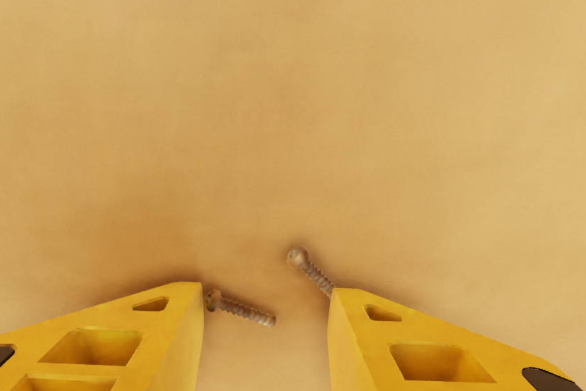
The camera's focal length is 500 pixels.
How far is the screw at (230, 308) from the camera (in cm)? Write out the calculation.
True span ≈ 1.5 cm
Opposite edges: (206, 297), (272, 327)
Apparent span = √((272 - 206)² + (327 - 297)²) = 72 px
Depth = focal length · true span / apparent span = 500 · 1.5 / 72 = 10.4 cm
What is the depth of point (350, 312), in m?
0.081
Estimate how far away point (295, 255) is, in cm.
8.8
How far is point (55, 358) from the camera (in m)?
0.068
